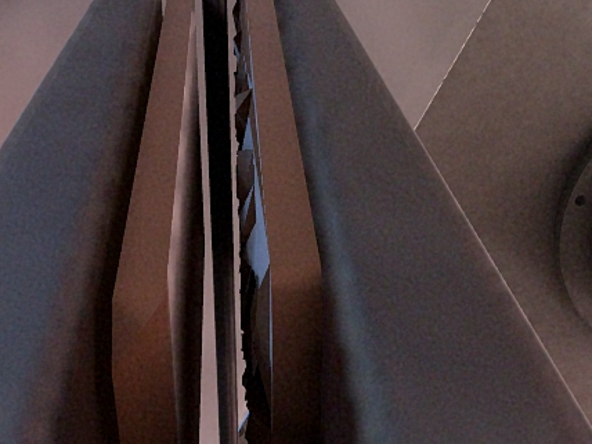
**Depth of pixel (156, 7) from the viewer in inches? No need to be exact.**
3 inches

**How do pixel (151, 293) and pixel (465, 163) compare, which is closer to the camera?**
Pixel (151, 293)

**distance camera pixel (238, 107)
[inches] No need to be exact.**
2 inches

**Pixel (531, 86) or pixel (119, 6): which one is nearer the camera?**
Pixel (119, 6)

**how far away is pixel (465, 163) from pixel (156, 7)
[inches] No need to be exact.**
19 inches

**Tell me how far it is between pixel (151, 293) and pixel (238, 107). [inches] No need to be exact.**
1 inch

